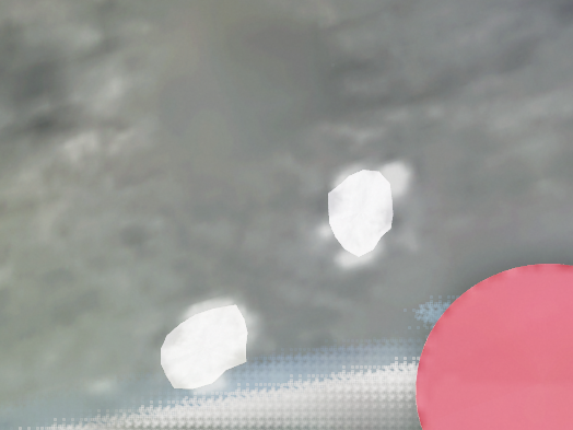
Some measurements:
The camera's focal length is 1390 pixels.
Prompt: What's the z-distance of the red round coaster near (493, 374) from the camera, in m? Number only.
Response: 0.487

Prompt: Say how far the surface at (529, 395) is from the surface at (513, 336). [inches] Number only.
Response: 0.9

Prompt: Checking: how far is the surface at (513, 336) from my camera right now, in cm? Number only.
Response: 49.1

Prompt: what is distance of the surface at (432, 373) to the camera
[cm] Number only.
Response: 49.3

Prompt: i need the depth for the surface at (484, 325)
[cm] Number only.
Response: 49.6

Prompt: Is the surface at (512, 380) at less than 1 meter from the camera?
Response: Yes.

